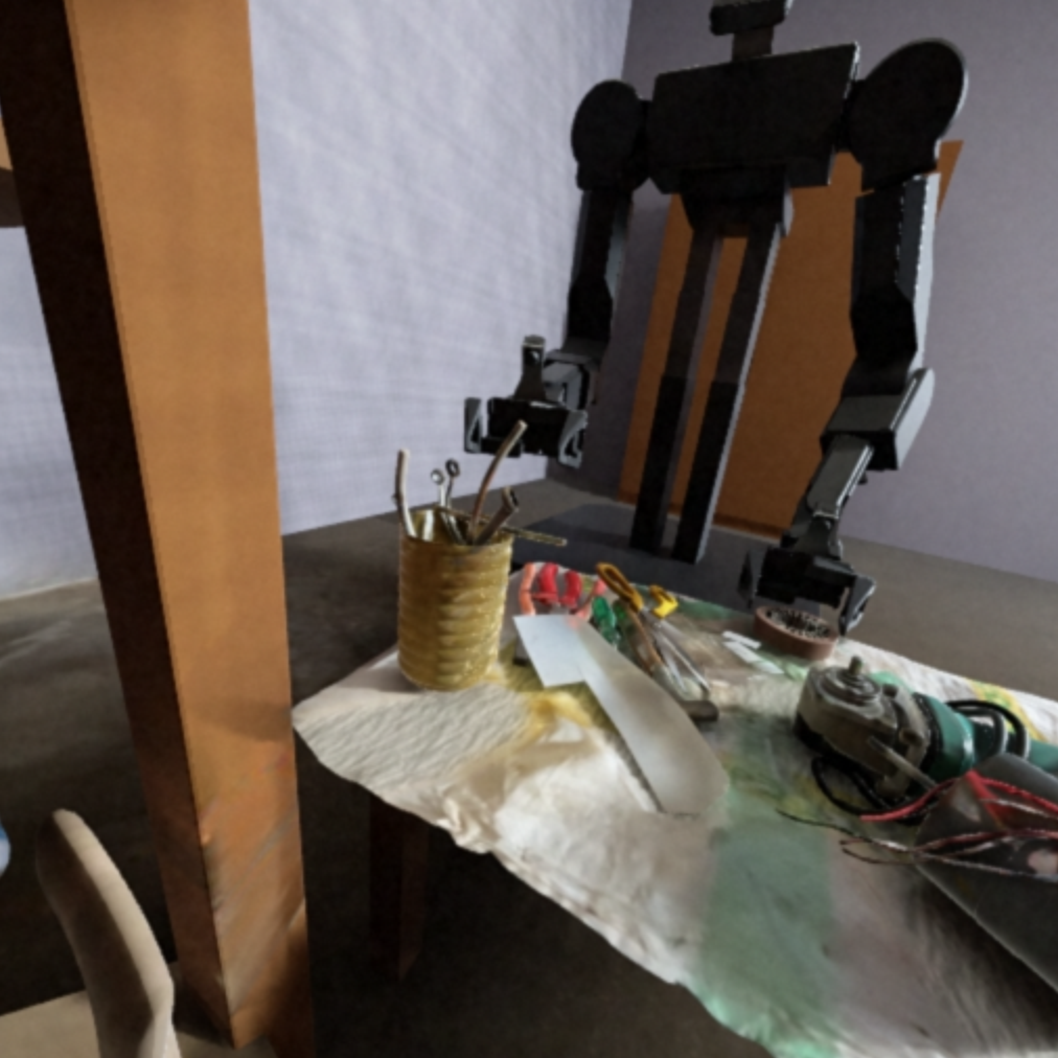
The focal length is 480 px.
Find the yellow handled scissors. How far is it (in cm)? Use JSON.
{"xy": [663, 645], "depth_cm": 51.2}
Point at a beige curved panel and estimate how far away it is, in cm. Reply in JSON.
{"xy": [113, 973], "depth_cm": 13.6}
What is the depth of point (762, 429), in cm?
215.1
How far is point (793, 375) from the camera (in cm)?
204.3
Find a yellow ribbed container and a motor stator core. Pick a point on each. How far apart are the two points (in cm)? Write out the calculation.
Yellow ribbed container: at (456, 626), depth ≈ 38.1 cm
Motor stator core: at (824, 638), depth ≈ 55.3 cm
Difference in the image plane ≈ 39.3 cm
Depth difference = 55.3 − 38.1 = 17.2 cm
Straight-line distance = √(difference in the image plane² + depth difference²) = √(39.3² + 17.2²) = 42.9 cm
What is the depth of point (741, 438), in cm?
220.1
